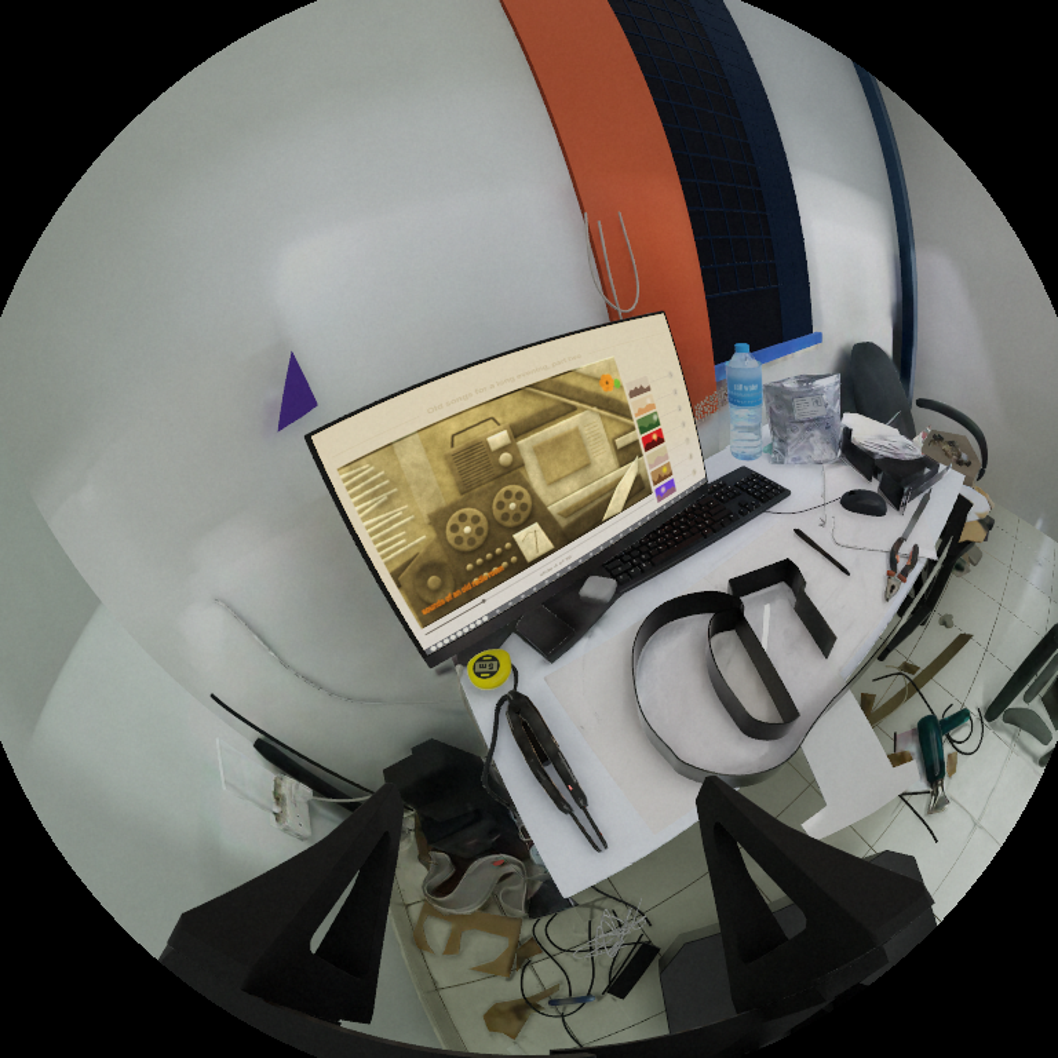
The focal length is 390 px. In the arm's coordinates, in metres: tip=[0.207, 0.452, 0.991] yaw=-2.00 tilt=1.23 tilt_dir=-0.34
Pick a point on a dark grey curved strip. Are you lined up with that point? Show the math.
Dark grey curved strip: at (758, 689)
Going straight down, the gripper lands at: (643, 881)
Gap right in the image ≈ 0.198 m
Gap up in the image ≈ 0.184 m
Image right, in the arm's axes = (cos(yaw), sin(yaw)) = (cos(-2.00), sin(-2.00)) = (-0.416, -0.909)
Image up, in the arm's axes = (-sin(yaw), cos(yaw)) = (0.909, -0.416)
Move = gap right * image right + gap up * image up = 0.198 * (-0.416, -0.909) + 0.184 * (0.909, -0.416) = (0.085, -0.257) m
Target = tip + move = (0.207, 0.452) + (0.085, -0.257) = (0.292, 0.195) m
Length of the move = sqrt(0.085^2 + (-0.257)^2) = 0.271 m
Lined up (within 0.02 m)? 0.271 >= 0.02, so no
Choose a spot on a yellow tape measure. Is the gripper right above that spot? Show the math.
Yellow tape measure: at (496, 674)
Going straight down, the gripper lands at: (643, 881)
Gap right in the image ≈ -0.144 m
Gap up in the image ≈ 0.275 m
Image right, in the arm's axes = (cos(yaw), sin(yaw)) = (cos(-2.00), sin(-2.00)) = (-0.416, -0.909)
Image up, in the arm's axes = (-sin(yaw), cos(yaw)) = (0.909, -0.416)
Move = gap right * image right + gap up * image up = -0.144 * (-0.416, -0.909) + 0.275 * (0.909, -0.416) = (0.310, 0.016) m
Target = tip + move = (0.207, 0.452) + (0.310, 0.016) = (0.517, 0.468) m
Length of the move = sqrt(0.310^2 + 0.016^2) = 0.310 m
Lined up (within 0.02 m)? 0.310 >= 0.02, so no
